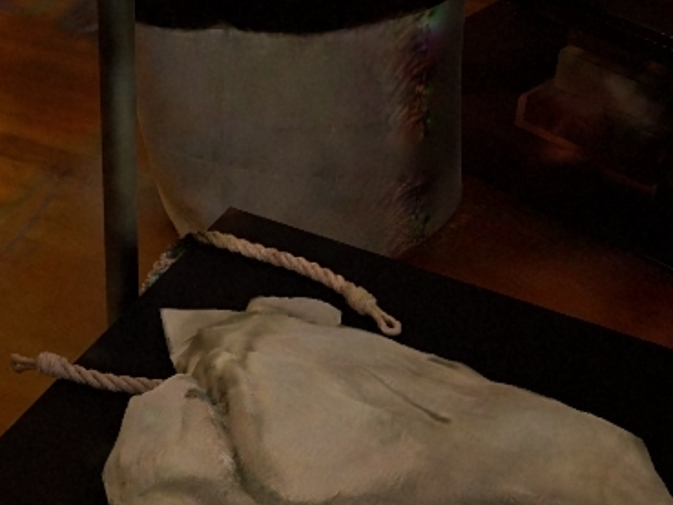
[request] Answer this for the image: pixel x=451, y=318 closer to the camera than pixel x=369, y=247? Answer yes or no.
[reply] yes
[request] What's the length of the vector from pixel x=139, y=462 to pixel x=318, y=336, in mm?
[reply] 186
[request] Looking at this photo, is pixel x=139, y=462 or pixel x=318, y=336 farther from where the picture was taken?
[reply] pixel x=318, y=336
